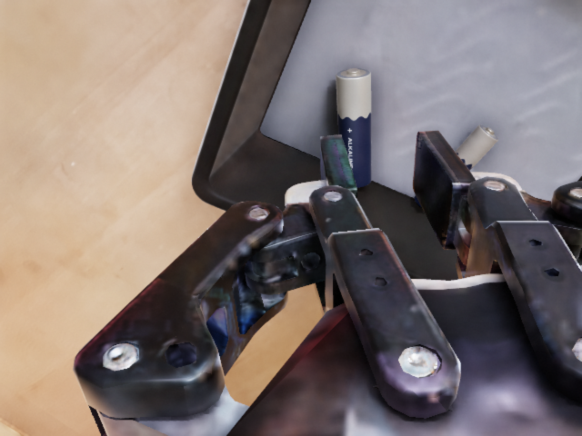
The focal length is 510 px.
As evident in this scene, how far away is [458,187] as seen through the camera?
0.429 ft

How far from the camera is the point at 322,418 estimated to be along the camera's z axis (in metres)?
0.074

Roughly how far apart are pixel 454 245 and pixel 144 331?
89 millimetres

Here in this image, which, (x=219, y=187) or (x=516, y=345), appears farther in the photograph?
(x=219, y=187)

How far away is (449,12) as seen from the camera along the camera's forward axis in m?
0.195

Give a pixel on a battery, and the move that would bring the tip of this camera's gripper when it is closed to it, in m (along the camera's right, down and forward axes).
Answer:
[477, 138], offset (0.049, -0.014, 0.043)

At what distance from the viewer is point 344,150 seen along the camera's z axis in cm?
15.1

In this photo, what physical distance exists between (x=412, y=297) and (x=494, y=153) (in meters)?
0.161

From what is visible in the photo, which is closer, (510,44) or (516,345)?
(516,345)

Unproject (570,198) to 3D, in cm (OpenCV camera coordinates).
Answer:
(6.4, -0.4, 11.7)

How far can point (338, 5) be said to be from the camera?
198mm

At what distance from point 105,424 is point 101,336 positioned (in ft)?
0.047

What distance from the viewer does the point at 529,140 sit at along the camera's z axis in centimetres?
21.8

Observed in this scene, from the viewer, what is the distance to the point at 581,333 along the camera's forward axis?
0.076 m

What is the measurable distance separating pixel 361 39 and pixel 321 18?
0.059 ft

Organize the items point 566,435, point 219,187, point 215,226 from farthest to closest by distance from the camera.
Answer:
1. point 219,187
2. point 215,226
3. point 566,435

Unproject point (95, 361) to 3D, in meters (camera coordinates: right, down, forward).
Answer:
(-0.031, 0.023, 0.081)

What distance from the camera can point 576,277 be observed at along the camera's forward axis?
0.087 m
